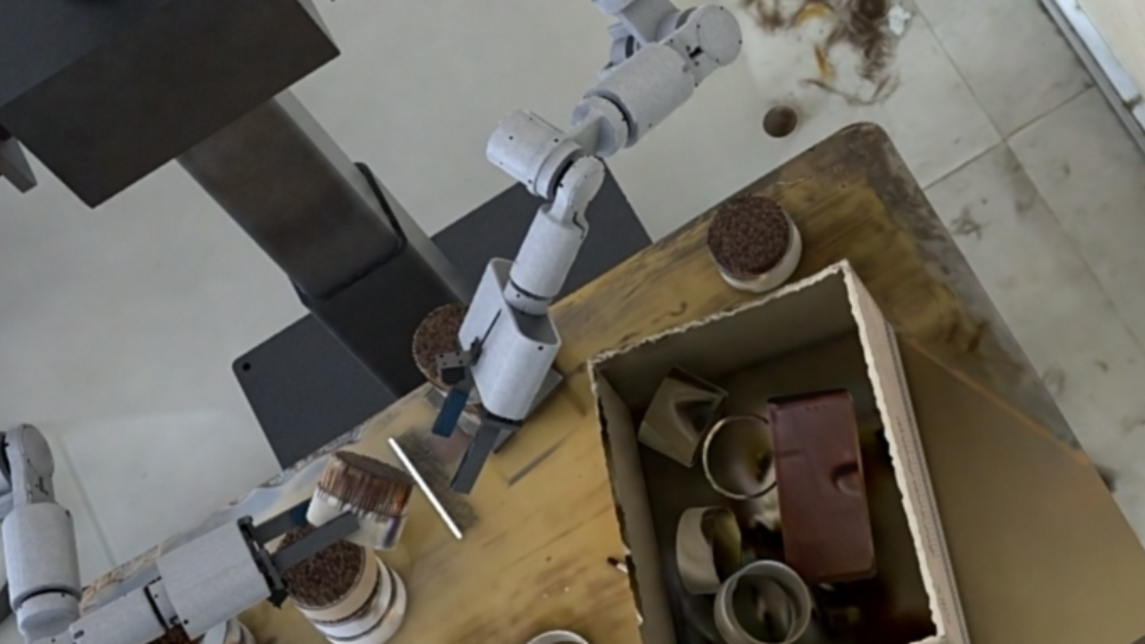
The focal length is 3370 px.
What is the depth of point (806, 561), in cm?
342.2
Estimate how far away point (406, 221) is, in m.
3.962
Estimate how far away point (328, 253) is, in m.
3.798
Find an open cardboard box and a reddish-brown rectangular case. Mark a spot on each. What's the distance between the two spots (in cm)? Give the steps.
Open cardboard box: pixel (695, 344), depth ≈ 353.8 cm
Reddish-brown rectangular case: pixel (830, 427), depth ≈ 347.9 cm
Difference across the image ≈ 16.3 cm
Depth difference = 353.8 − 347.9 = 5.9 cm
Straight-line distance = √(difference across the image² + depth difference²) = √(16.3² + 5.9²) = 17.3 cm
